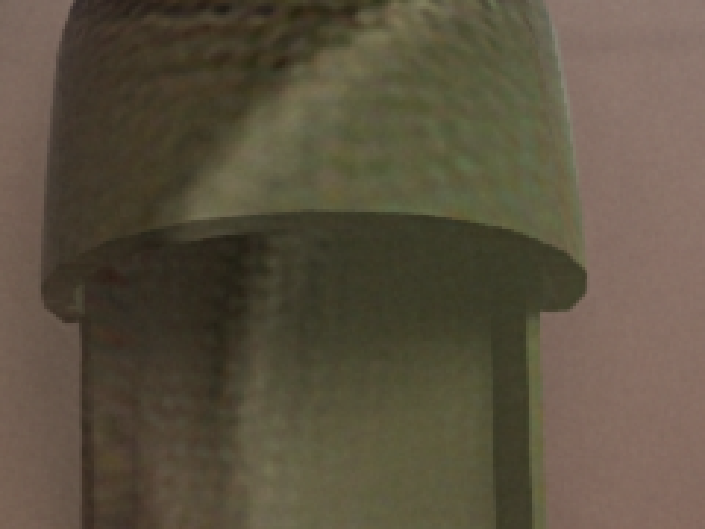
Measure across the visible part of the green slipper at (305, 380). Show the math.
Real size ≈ 7.2 cm
Opposite edges: (82, 380), (542, 380)
Size in the image = 542 − 82 = 460 px
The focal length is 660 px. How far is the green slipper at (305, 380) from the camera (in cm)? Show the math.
Depth = focal length × real size / size in the image = 660 × 7.2 / 460 = 10.3 cm
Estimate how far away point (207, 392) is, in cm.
10.6
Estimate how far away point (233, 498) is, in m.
0.10
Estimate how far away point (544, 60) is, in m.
0.09
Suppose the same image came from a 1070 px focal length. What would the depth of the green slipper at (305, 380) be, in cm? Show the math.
Depth = focal length × real size / size in the image = 1070 × 7.2 / 460 = 16.7 cm
